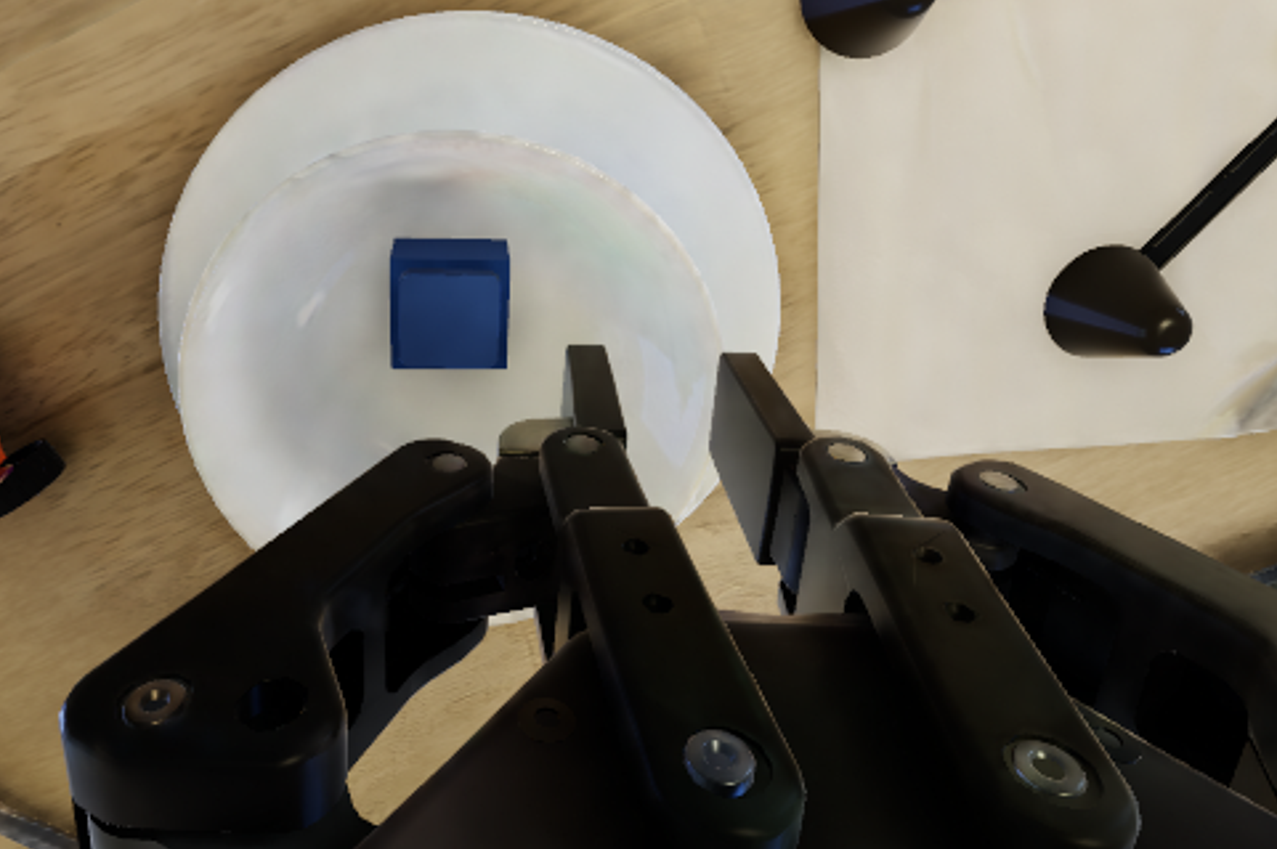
### open gripper how much for the blue toy block at (x=460, y=290)?
The blue toy block at (x=460, y=290): about 1.2 inches.

### I want to know how far the blue toy block at (x=460, y=290) is from the camera.
I'd say 9.3 inches.

### how far is it the blue toy block at (x=460, y=290) to the white napkin at (x=973, y=115)
Just about 6.1 inches.

